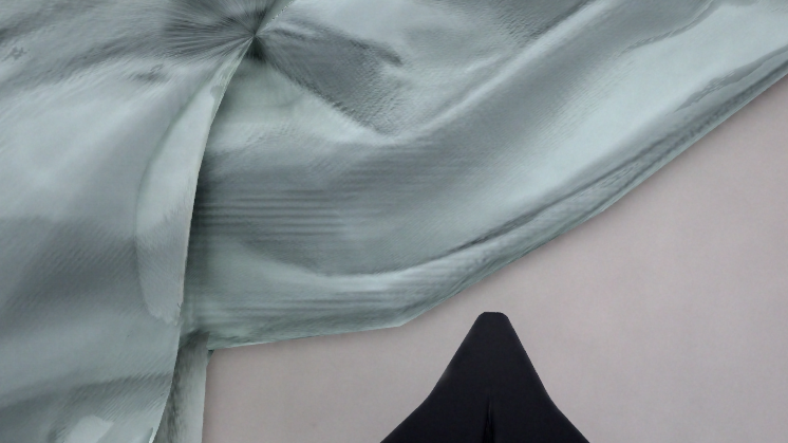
L/R of the surface at (x=173, y=197) w.r.t. gripper: left
fingertip plane to the surface at (x=402, y=151): 0.11m
side offset from the gripper to the surface at (x=402, y=151): left: 0.03m
end effector advance needed to reach the surface at (x=173, y=197): 0.09m
